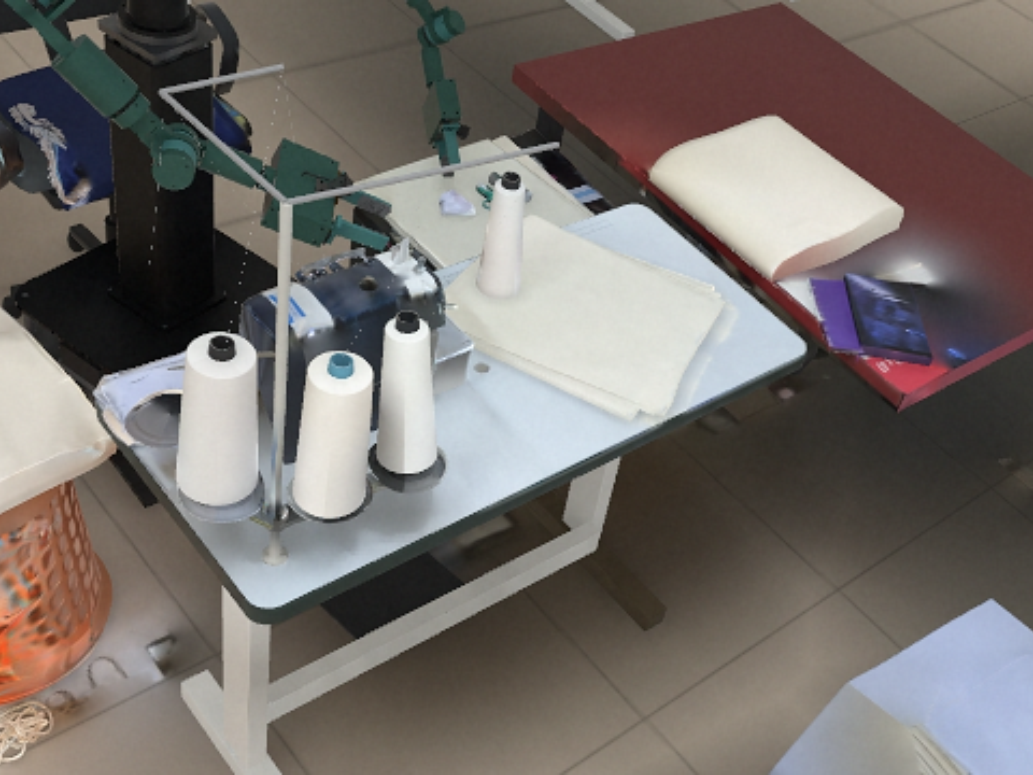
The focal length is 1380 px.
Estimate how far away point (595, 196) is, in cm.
314.0
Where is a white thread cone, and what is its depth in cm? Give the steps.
Location: (207, 407)
Edges: (181, 418), (258, 418)
Size in pixels = 258 - 181 = 77 px
Real size ≈ 9.8 cm
Depth = focal length × real size / size in pixels = 1380 × 9.8 / 77 = 175.6 cm
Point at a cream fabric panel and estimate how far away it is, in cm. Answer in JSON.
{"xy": [618, 315], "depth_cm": 256.8}
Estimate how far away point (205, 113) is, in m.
2.58
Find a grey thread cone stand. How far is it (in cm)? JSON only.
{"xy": [242, 511], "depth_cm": 192.7}
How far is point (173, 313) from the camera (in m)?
2.80
